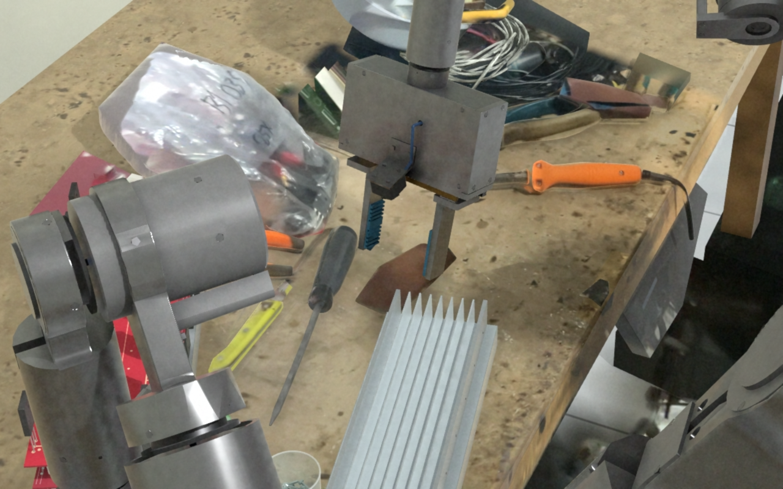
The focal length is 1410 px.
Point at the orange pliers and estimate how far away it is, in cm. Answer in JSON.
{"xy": [282, 242], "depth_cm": 136.4}
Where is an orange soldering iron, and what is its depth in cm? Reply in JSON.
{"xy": [549, 178], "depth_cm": 141.7}
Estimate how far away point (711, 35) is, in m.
1.133
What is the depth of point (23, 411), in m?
1.009
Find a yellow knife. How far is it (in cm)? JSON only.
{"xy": [256, 320], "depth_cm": 128.0}
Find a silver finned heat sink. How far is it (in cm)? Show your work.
Location: (432, 395)
Edges: (362, 383), (480, 412)
Size in the image = sqrt((480 - 362)^2 + (412 - 383)^2) = 122 px
Physical size: about 10.2 cm
Depth = focal length * physical size / size in the image = 1410 * 10.2 / 122 = 117.9 cm
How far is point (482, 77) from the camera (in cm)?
151.2
